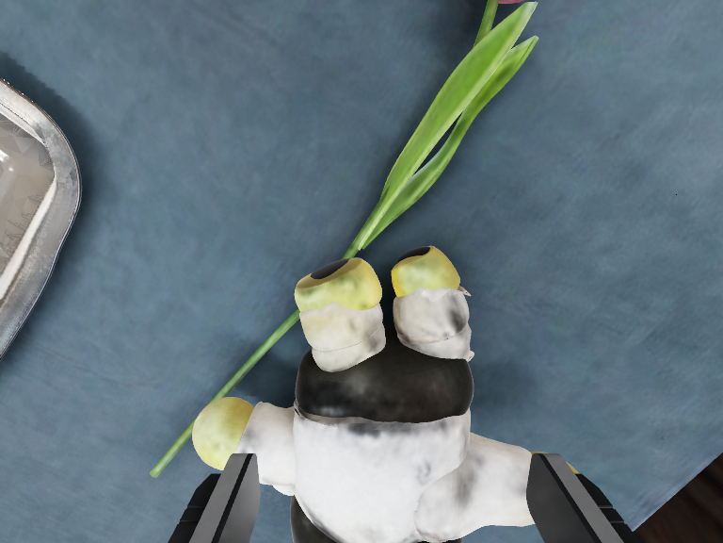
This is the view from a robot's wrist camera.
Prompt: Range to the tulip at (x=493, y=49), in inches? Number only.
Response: 4.8

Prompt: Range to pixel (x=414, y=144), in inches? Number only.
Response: 6.0

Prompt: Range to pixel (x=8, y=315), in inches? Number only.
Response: 6.9

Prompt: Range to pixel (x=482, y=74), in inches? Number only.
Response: 4.9

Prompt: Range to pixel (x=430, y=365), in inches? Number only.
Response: 5.7

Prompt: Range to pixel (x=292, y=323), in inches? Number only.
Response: 7.4

